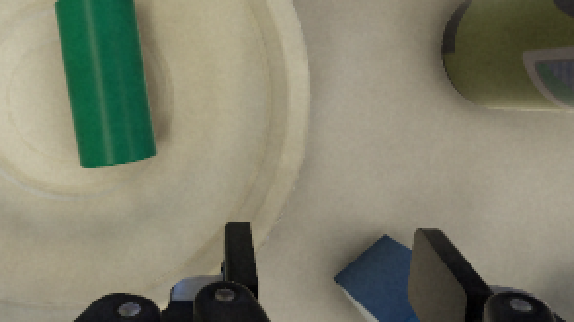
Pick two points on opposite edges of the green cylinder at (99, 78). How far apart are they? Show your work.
Real size: about 2.8 cm
Edge pixels: (66, 84), (144, 72)
Size in pixels = sqrt((144 - 66)^2 + (84 - 72)^2) = 79 px
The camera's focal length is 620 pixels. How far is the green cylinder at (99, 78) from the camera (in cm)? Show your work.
Distance from the camera = focal length * real size / size in pixels = 620 * 2.8 / 79 = 22.0 cm
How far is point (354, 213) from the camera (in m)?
0.260
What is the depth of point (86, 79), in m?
0.214
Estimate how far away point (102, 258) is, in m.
0.223
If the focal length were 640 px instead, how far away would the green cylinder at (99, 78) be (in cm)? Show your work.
Distance from the camera = focal length * real size / size in pixels = 640 * 2.8 / 79 = 22.7 cm
